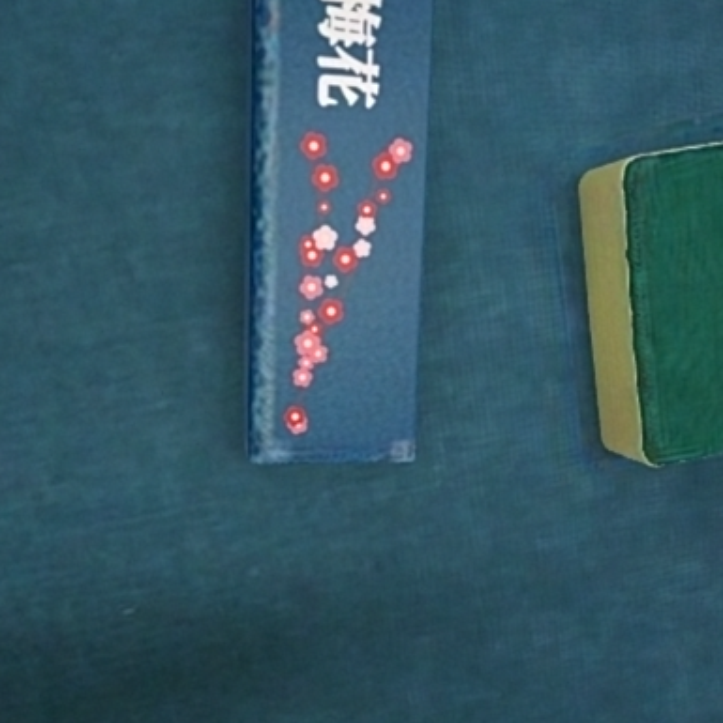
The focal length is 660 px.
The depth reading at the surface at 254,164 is 7.7 inches.
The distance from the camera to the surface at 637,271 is 9.1 inches.
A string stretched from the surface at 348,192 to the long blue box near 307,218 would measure 0.6 inches.
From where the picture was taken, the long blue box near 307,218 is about 7.8 inches away.
